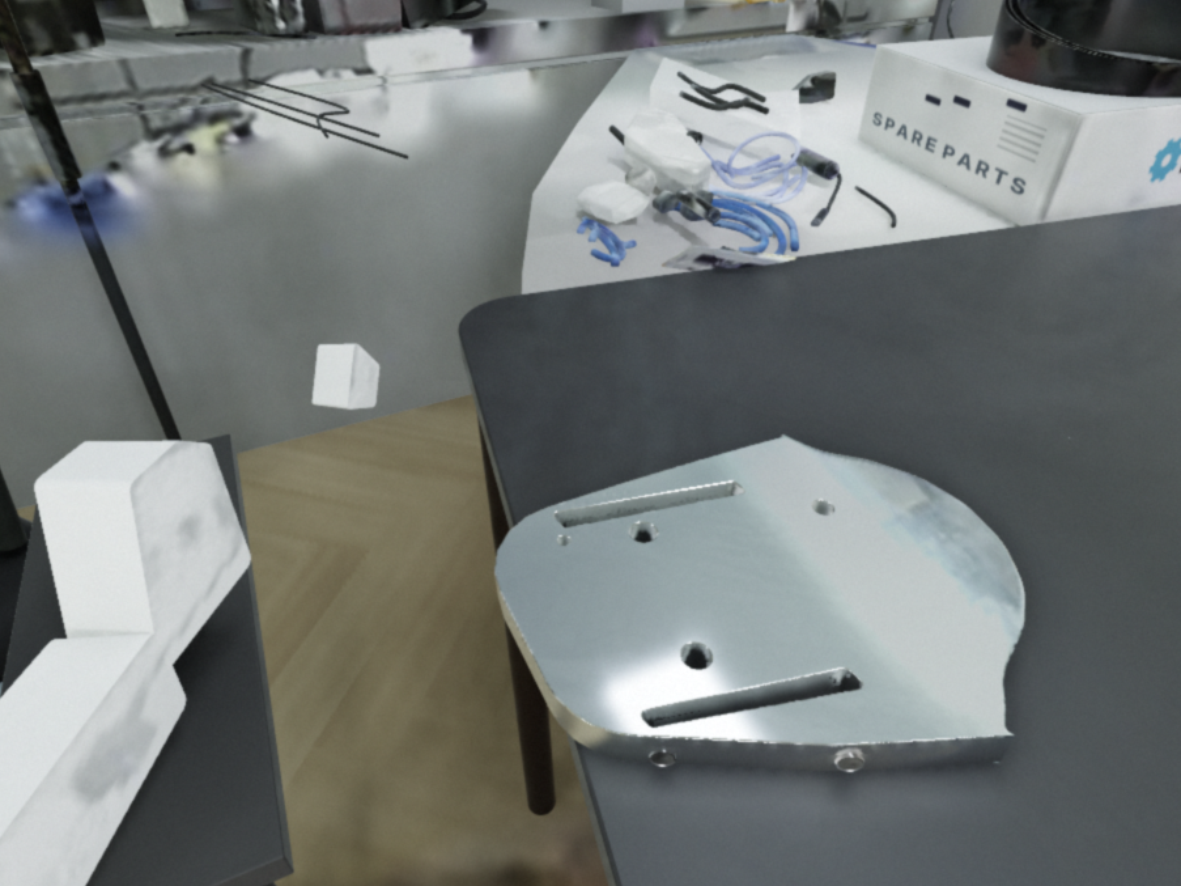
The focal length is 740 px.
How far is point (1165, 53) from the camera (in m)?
0.808
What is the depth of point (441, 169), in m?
1.452
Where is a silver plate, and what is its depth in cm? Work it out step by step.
Pixel: (726, 571)
Edges: (499, 602), (1024, 602)
Apparent size = 1024 - 499 = 525 px
Real size ≈ 22.4 cm
Depth = focal length * real size / apparent size = 740 * 22.4 / 525 = 31.6 cm
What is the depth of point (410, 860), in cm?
95.7
